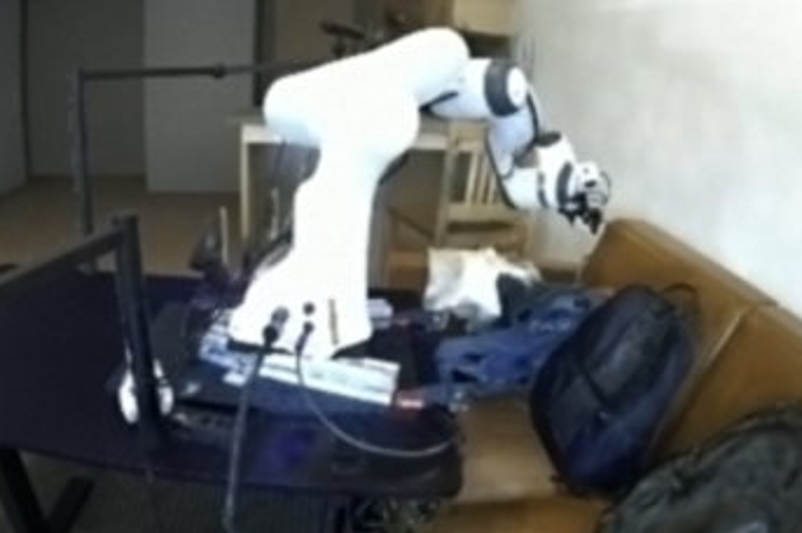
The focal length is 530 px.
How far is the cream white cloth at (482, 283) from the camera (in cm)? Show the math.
True size ≈ 20.6 cm
Edge pixels: (482, 247), (482, 326)
Apparent size = 326 - 247 = 79 px
Distance = focal length · true size / apparent size = 530 · 20.6 / 79 = 138.2 cm
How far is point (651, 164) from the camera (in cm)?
132.0
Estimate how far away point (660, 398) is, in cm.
82.0
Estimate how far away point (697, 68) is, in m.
1.073
